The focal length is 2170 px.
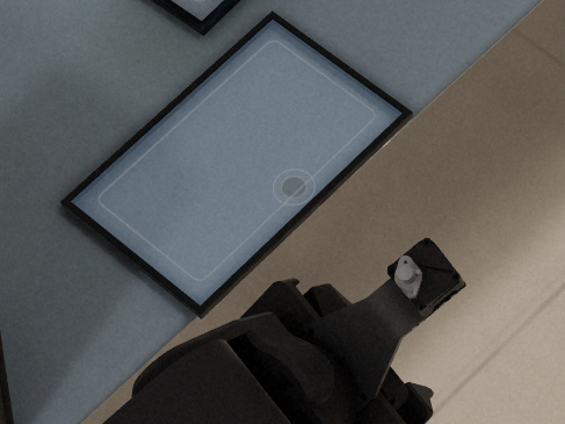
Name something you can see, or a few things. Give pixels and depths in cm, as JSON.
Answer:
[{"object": "black-framed rectangular panel", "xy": [250, 124], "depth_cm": 169.4}]

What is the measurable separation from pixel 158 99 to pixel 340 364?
29.01 inches

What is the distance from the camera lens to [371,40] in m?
1.74

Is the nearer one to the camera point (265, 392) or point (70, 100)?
point (265, 392)

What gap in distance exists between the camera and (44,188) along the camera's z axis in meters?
1.69

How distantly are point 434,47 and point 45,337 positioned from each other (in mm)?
387

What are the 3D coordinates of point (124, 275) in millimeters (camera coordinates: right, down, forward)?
(-119, 48, 1642)

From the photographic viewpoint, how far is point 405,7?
5.743 ft

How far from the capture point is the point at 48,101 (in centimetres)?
173.2

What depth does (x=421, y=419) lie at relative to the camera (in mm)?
1033

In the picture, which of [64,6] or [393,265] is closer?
[393,265]

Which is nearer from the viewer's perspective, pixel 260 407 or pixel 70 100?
pixel 260 407

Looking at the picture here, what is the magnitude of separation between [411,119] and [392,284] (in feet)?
2.29

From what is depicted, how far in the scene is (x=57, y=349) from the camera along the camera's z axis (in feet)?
5.30

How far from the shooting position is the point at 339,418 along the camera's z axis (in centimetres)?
100.4

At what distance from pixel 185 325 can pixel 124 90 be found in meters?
0.22

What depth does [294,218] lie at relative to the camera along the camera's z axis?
1.64 m

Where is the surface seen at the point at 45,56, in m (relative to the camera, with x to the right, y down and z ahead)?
(-0.190, -0.125, 1.755)
